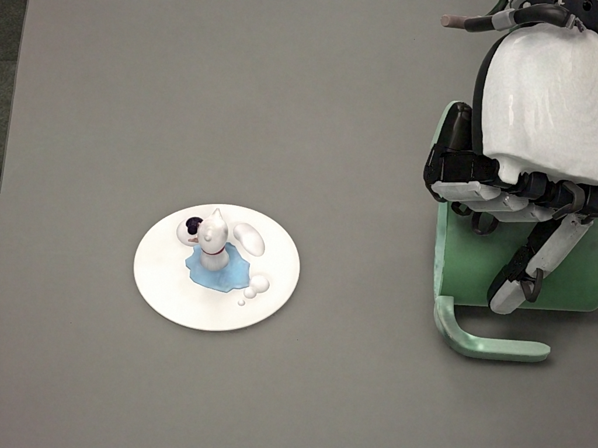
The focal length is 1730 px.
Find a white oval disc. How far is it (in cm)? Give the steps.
Location: (239, 263)
Edges: (133, 268), (299, 268)
Size in pixels = 299 - 133 = 166 px
Real size ≈ 10.7 cm
Depth = focal length * real size / size in pixels = 1730 * 10.7 / 166 = 111.5 cm
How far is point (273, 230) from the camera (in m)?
1.141
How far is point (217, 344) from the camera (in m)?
1.079
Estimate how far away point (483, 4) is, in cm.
130.8
